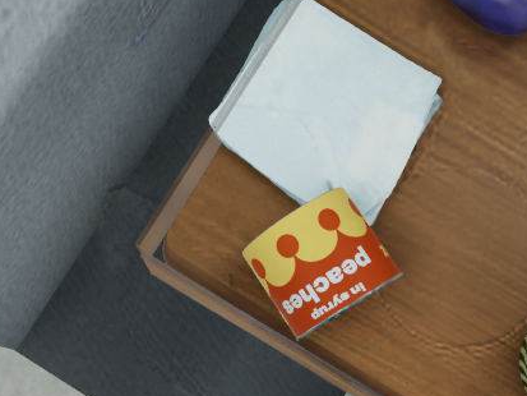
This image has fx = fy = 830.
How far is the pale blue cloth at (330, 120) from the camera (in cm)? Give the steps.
Physical size ≈ 10.9 cm
Edges: (286, 193), (378, 41)
Size in the image = √((378 - 286)² + (193 - 41)²) = 178 px
Distance from the camera = focal length · physical size / size in the image = 830 · 10.9 / 178 = 50.8 cm
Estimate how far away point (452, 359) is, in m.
0.47
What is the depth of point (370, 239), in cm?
42.8
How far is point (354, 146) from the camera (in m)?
0.48
